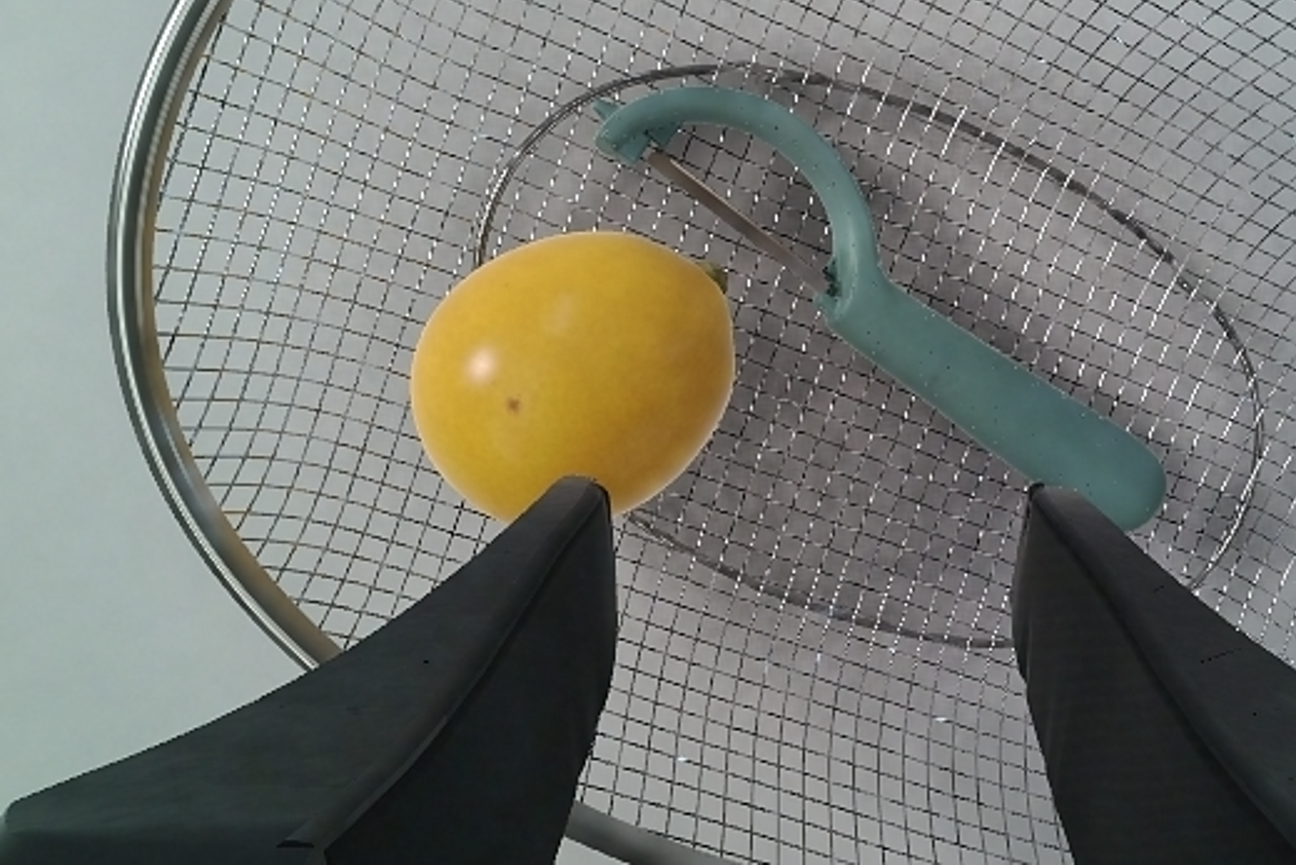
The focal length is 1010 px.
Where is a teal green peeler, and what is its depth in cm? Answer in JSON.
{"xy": [918, 342], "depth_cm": 23.0}
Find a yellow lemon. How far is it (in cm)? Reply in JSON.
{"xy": [581, 340], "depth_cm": 18.2}
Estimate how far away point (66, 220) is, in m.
0.23
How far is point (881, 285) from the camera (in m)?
0.23
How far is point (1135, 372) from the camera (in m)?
0.28
